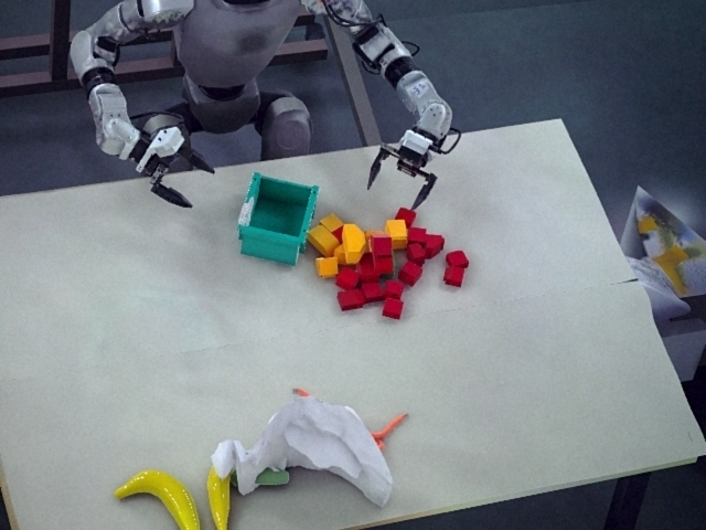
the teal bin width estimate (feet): 0.4
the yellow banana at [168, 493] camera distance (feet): 13.7
